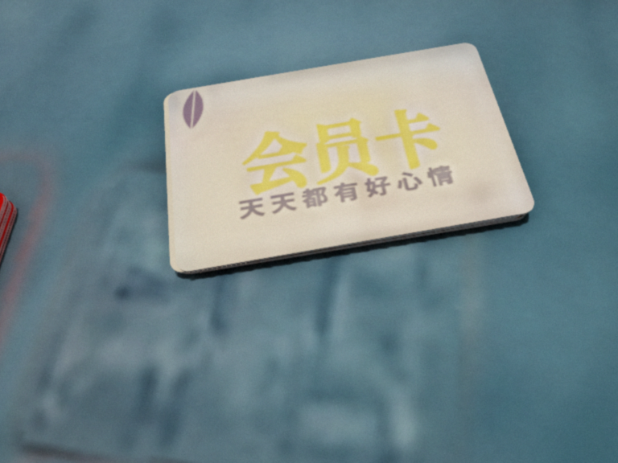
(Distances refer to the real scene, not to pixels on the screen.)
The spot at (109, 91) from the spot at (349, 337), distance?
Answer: Around 0.100 m, point to point.
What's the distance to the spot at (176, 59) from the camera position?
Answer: About 0.164 m.
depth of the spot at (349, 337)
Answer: 0.123 m or so.
